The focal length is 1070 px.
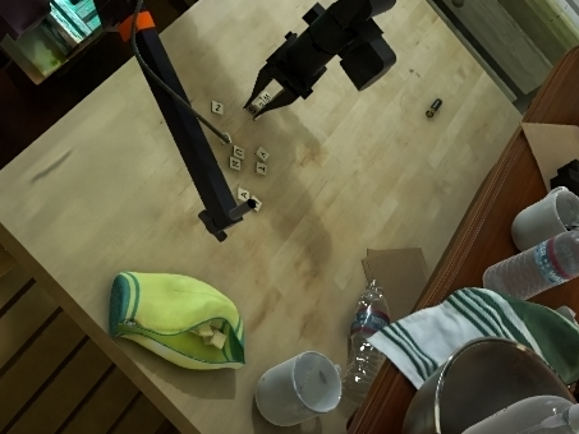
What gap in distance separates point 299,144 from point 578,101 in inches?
23.61

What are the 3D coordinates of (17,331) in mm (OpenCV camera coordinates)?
(-490, 205, 1935)

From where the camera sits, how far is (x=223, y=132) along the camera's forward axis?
159.4 cm

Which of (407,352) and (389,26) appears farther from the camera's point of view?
(389,26)

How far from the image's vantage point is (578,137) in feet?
6.291

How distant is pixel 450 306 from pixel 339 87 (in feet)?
1.592

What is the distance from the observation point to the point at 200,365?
137.0 cm

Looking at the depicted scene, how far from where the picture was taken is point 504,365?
1383mm

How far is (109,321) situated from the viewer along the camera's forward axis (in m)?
1.338

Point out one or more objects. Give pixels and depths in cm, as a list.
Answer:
- water bottle (574,257): 146.8 cm
- yellow pencil case (207,333): 138.6 cm
- white mug (311,383): 144.9 cm

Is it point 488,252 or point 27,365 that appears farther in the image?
point 27,365

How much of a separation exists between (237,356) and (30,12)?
55.4 centimetres

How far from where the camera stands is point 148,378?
1.347 meters

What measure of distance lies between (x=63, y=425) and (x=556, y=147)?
1.178 meters

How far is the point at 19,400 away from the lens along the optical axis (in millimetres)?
1888

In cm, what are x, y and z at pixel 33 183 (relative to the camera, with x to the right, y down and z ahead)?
(-32.2, -4.3, 134.9)

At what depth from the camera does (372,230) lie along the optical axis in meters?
1.720

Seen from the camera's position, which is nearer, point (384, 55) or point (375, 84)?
point (384, 55)
